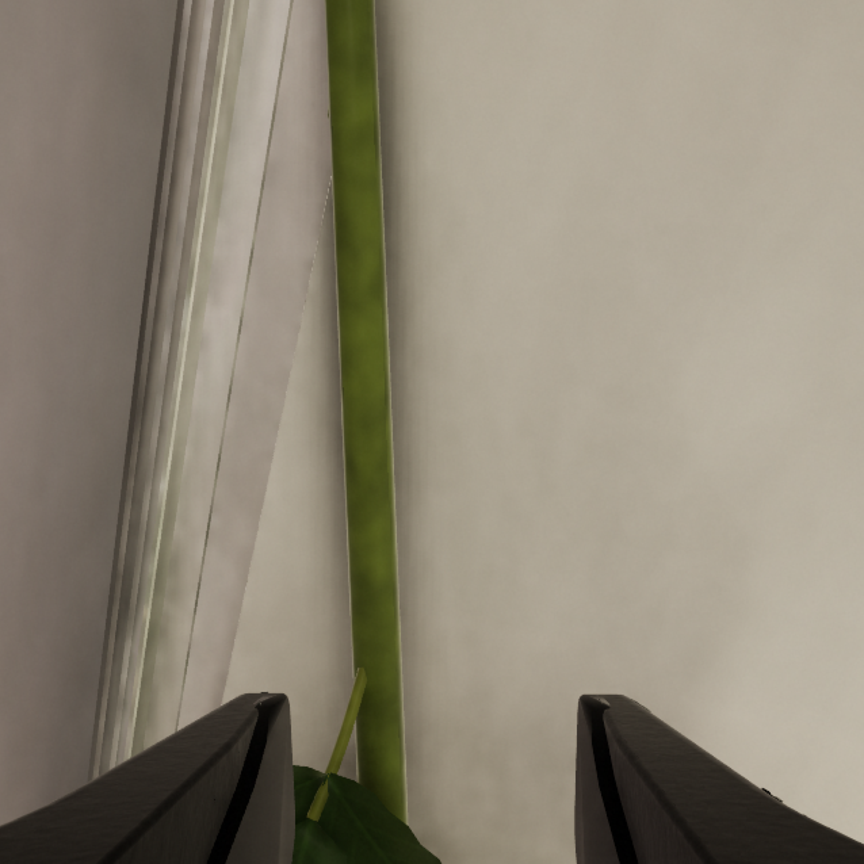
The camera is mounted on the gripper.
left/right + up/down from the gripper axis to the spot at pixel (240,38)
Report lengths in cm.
3.0 cm to the left, then 5.8 cm up
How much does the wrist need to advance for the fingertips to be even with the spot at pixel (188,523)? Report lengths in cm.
Roughly 10.6 cm
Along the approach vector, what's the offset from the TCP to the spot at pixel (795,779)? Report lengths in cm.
Roughly 6.4 cm
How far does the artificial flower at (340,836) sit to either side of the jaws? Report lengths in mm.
14 mm to the left
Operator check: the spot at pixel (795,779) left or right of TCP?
Right
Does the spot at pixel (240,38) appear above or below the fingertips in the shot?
Above
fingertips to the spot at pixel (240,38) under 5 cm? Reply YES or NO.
NO
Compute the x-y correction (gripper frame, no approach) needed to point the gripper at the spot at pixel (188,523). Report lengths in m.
0.047 m to the left, then 0.026 m down
